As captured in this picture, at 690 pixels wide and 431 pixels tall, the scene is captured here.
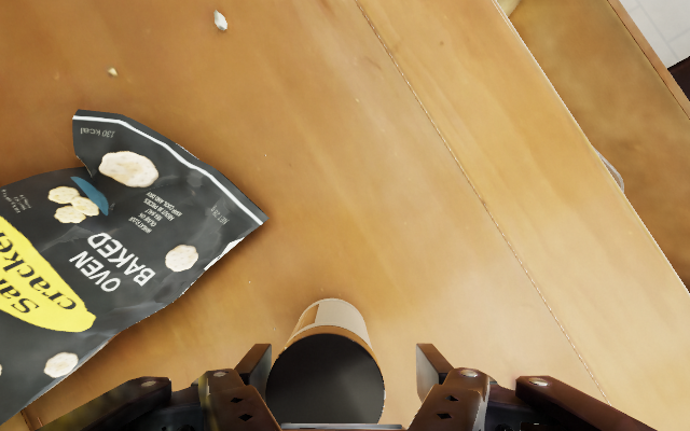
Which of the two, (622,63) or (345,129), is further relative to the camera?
(622,63)

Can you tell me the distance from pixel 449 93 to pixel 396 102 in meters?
0.036

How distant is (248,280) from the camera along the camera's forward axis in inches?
8.68

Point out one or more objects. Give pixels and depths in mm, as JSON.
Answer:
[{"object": "black snack bag", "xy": [100, 273], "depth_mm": 177}]

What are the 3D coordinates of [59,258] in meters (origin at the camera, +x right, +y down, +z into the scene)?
(-0.141, 0.021, 0.172)

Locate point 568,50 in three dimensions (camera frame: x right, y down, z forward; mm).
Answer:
(282, -209, 440)

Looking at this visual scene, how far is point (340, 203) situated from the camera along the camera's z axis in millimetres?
225

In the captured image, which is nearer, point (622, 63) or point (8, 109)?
point (8, 109)

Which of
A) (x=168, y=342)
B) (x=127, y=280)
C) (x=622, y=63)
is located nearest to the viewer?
(x=127, y=280)

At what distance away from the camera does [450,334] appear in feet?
0.720

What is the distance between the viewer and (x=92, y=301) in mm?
180

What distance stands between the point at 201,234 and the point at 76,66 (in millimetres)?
147

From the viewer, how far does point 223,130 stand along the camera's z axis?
22.8cm

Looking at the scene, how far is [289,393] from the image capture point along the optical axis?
128 mm

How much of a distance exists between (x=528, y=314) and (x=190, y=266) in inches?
8.26

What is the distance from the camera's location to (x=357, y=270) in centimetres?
22.2

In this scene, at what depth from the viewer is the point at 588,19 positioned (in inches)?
15.66

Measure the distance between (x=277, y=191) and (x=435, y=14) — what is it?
0.160 m
